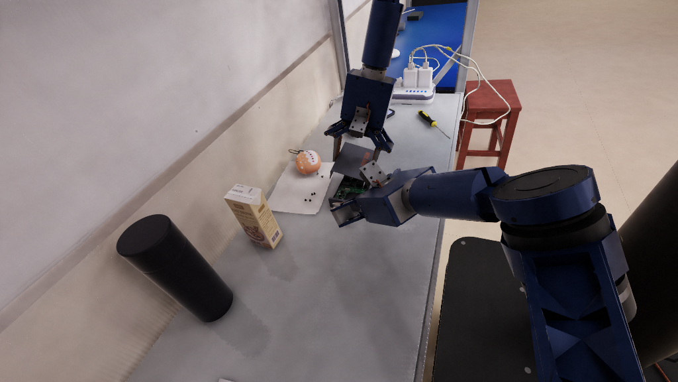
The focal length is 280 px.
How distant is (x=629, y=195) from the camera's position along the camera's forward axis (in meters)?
1.348

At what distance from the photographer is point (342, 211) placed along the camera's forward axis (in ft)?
1.402

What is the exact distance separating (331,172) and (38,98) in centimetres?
41.4

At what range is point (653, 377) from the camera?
1.900 ft

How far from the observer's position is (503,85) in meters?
1.390

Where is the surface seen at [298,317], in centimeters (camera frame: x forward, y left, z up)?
(44.3, 6.3, -19.8)

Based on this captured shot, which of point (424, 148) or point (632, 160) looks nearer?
point (424, 148)

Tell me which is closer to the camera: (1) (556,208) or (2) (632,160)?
(1) (556,208)

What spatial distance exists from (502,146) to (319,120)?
988 millimetres

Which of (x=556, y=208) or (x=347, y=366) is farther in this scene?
(x=347, y=366)

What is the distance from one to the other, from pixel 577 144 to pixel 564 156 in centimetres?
15.8

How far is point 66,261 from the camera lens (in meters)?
0.348

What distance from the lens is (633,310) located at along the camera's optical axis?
0.185 metres

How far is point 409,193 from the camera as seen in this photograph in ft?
1.017

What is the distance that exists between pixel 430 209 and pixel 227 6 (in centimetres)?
52.6

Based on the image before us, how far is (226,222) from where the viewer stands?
58.3 centimetres

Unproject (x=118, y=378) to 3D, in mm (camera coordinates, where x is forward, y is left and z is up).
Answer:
(420, 330, -279)

